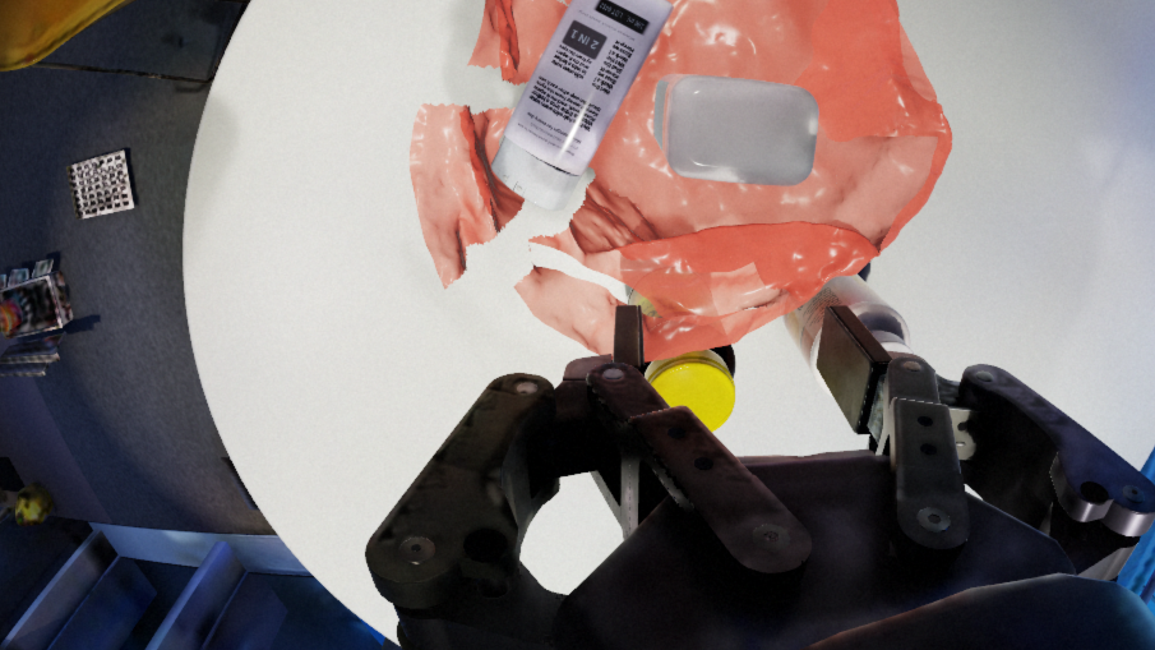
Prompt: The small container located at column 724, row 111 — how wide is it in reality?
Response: 1.6 inches

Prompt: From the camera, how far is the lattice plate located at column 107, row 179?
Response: 50.6 inches

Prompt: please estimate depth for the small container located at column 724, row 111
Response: 8.0 inches

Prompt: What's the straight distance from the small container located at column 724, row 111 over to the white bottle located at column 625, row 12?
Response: 3.2 inches

